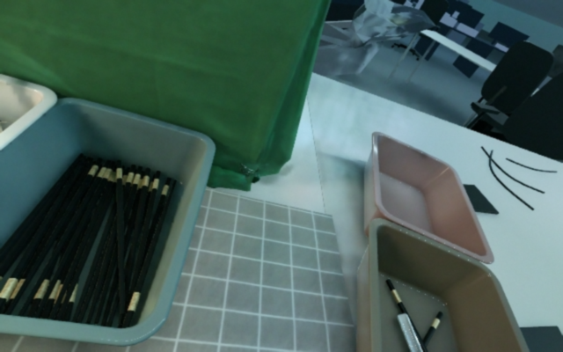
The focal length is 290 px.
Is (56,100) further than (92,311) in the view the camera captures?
Yes

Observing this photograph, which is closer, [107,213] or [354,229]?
[107,213]

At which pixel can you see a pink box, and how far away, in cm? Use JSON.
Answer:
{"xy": [389, 172], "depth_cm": 72.9}

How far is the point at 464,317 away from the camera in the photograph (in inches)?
17.88

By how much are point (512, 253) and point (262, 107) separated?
70.6 cm

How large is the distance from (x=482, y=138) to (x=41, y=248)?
150.9 centimetres

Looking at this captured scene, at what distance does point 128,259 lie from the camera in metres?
0.358

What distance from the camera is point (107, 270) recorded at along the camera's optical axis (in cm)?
34.2

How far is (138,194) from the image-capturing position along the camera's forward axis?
429 millimetres

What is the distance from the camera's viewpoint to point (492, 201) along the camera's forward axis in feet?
2.785

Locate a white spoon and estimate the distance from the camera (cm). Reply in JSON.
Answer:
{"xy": [413, 345], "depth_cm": 40.3}

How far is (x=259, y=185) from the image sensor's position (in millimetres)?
553

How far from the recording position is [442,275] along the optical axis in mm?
478

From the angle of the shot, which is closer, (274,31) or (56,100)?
(274,31)

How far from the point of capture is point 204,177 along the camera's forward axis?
15.31 inches

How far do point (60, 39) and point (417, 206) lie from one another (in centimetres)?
72.6

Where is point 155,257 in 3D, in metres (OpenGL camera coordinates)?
(-0.167, -0.108, -0.377)

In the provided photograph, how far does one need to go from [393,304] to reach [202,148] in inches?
15.40

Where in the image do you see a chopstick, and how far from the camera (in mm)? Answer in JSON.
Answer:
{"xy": [47, 308], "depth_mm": 294}

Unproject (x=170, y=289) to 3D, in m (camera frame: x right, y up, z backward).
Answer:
(-0.106, -0.108, -0.272)
